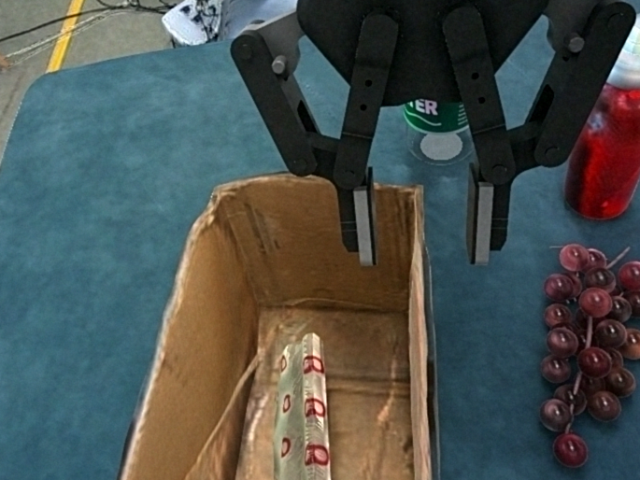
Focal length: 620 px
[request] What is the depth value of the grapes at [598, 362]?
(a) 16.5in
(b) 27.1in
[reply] a
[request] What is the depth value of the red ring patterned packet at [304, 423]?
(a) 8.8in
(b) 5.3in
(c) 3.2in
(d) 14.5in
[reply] d
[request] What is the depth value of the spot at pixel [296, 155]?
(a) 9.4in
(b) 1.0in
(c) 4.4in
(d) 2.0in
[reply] a
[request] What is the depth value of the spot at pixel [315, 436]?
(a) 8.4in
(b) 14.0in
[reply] b
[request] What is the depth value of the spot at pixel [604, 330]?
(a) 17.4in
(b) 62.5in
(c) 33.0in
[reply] a
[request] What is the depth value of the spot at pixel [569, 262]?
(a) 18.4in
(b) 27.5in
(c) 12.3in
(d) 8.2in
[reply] a
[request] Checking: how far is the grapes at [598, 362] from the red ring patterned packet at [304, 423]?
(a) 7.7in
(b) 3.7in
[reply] a
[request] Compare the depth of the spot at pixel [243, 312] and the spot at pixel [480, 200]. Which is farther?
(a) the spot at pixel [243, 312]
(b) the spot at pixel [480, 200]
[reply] a
